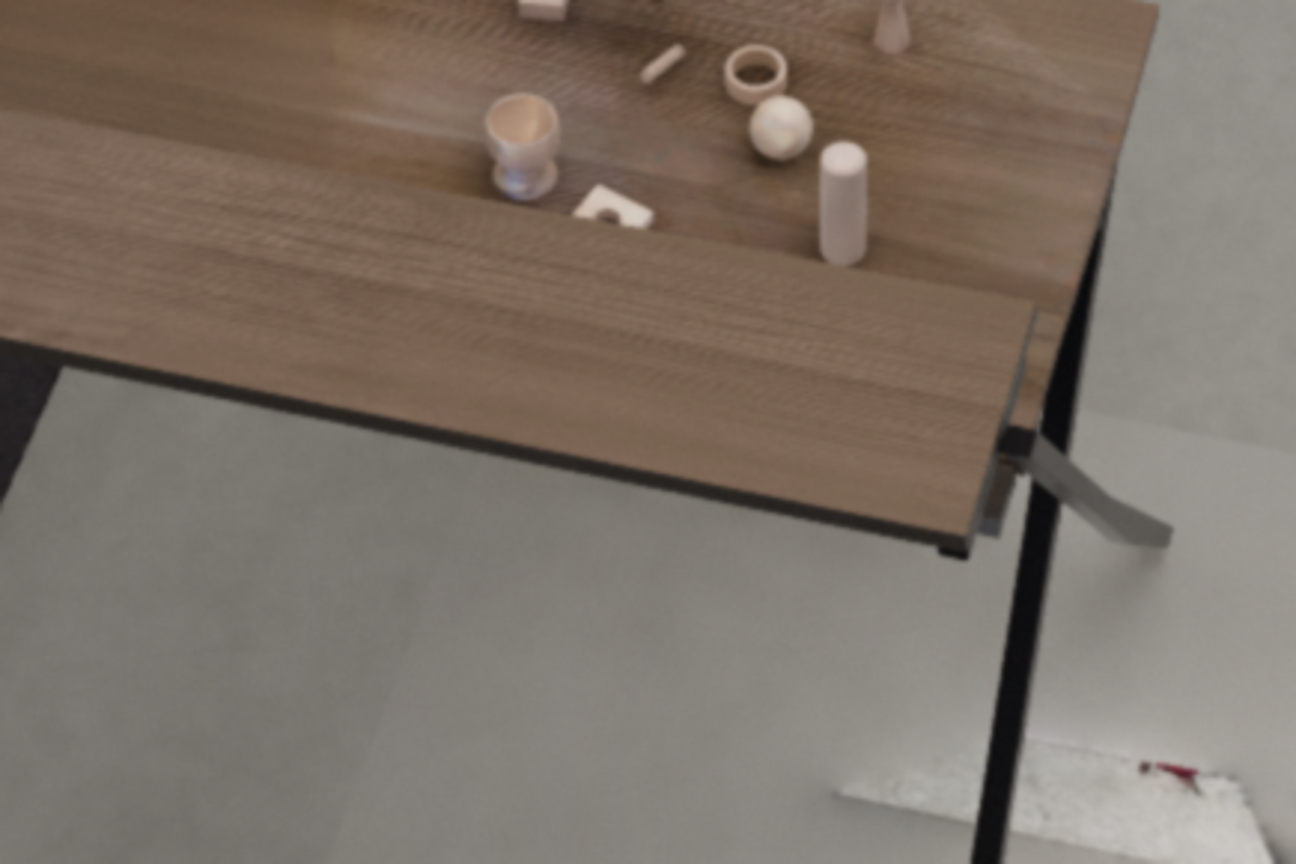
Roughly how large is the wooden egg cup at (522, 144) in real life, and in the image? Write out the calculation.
True size: about 7.0 cm
Edges: (522, 93), (522, 199)
Size in the image = 199 - 93 = 106 px
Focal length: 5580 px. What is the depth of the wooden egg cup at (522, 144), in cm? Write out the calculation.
Distance = focal length * true size / size in the image = 5580 * 7.0 / 106 = 368.5 cm
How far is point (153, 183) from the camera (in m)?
3.476
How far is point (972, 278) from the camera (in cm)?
359.6
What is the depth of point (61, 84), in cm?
371.0
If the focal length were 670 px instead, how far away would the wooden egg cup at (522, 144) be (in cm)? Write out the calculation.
Distance = focal length * true size / size in the image = 670 * 7.0 / 106 = 44.2 cm
